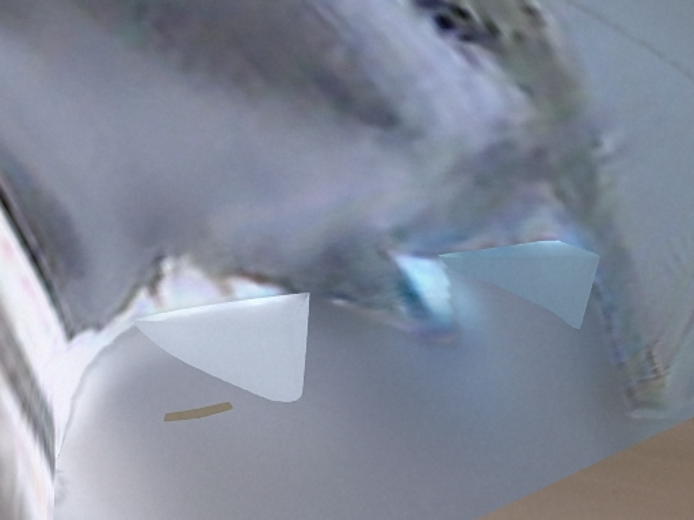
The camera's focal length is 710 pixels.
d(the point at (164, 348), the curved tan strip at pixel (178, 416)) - 0.8in.
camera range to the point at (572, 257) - 8.2in.
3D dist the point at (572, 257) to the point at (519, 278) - 0.6in.
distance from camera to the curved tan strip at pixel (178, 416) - 7.9in.
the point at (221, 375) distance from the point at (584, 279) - 4.4in.
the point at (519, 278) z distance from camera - 8.4in.
